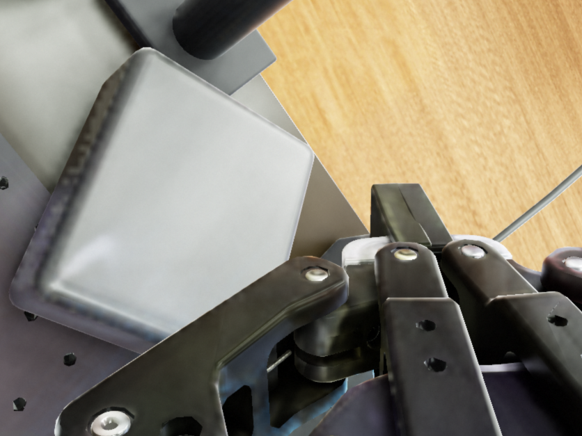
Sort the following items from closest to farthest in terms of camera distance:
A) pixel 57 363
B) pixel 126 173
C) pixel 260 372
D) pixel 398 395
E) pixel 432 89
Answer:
pixel 398 395 → pixel 260 372 → pixel 126 173 → pixel 57 363 → pixel 432 89

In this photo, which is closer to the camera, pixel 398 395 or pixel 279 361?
pixel 398 395

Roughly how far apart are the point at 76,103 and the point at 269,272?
8.40 inches

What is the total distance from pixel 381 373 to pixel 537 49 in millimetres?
1942

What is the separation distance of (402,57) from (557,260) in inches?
58.89

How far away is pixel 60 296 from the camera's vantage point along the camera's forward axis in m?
0.22

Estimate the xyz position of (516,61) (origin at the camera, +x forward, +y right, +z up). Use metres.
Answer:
(1.779, 0.642, 0.447)

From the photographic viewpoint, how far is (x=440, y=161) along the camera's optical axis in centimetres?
156.7

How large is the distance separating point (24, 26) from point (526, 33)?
1794 mm

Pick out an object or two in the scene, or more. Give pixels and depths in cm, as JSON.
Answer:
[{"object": "rounded rectangular box", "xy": [155, 208], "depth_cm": 24.8}]

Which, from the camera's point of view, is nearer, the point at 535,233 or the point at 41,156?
the point at 41,156

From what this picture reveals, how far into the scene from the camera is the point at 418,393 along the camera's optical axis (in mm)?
83

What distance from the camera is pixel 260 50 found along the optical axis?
1.108 ft

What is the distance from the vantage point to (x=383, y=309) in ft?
0.34

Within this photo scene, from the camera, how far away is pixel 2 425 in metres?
0.26

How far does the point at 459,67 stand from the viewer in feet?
5.41

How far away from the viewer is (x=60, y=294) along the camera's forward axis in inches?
8.73

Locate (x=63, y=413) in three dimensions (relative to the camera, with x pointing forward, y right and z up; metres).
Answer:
(0.087, -0.031, -0.026)
